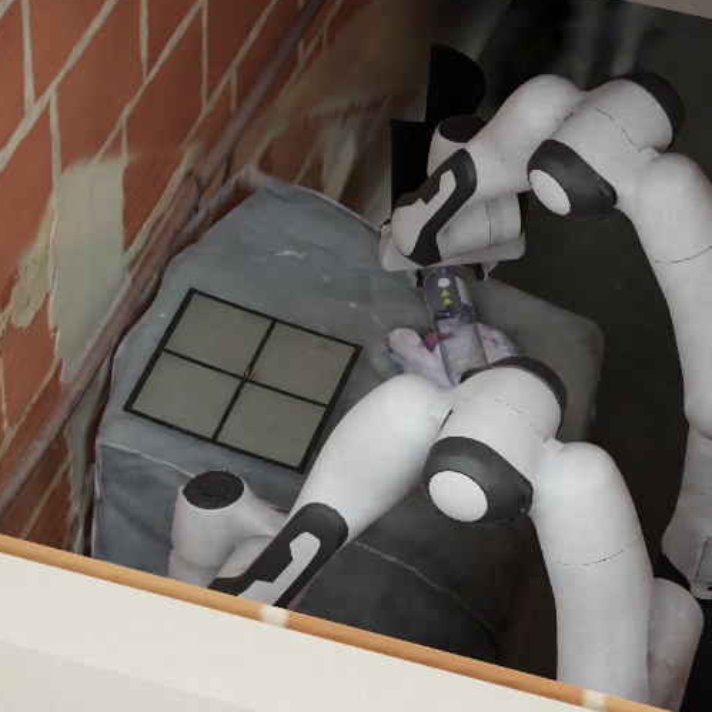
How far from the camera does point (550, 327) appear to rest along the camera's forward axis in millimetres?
4533

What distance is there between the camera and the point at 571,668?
347.7cm

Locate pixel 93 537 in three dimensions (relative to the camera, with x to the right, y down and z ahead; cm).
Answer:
(-35.8, 24.7, 434.3)

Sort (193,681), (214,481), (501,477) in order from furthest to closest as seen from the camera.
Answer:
(214,481) → (501,477) → (193,681)

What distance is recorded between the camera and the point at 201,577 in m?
3.718

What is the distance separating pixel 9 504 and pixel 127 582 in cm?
110.4

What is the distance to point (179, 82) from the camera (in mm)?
4531

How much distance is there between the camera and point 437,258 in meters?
4.188

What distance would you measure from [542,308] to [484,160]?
58.8cm

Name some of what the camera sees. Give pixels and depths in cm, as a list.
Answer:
- brown wall pipe [94,357]: 434.4 cm

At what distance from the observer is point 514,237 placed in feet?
13.847

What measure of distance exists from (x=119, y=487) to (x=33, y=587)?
129.1cm

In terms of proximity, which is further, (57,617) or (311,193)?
(311,193)

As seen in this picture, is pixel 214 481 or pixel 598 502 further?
pixel 214 481

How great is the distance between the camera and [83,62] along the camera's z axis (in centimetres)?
411.1

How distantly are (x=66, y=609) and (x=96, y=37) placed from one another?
52.68 inches

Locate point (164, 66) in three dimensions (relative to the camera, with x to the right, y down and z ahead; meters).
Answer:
(-0.267, -0.405, 4.449)

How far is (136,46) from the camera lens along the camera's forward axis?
4305 millimetres
